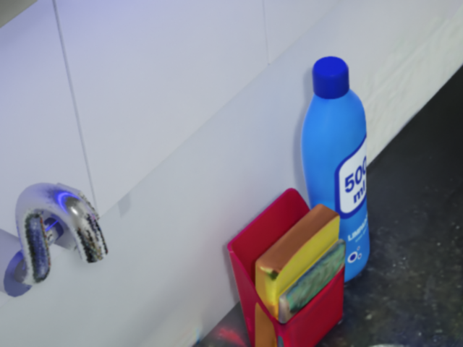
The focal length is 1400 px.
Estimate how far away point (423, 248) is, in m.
1.195
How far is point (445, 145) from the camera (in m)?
1.293
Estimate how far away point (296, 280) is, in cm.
105.9
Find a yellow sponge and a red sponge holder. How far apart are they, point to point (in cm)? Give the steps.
Yellow sponge: pixel (317, 237), depth ≈ 105.9 cm
Red sponge holder: pixel (281, 210), depth ≈ 109.4 cm
Offset across the image ≈ 3.4 cm
Depth offset = 109.4 - 105.9 = 3.5 cm
Distance = sqrt(offset across the image^2 + depth offset^2) = sqrt(3.4^2 + 3.5^2) = 4.9 cm
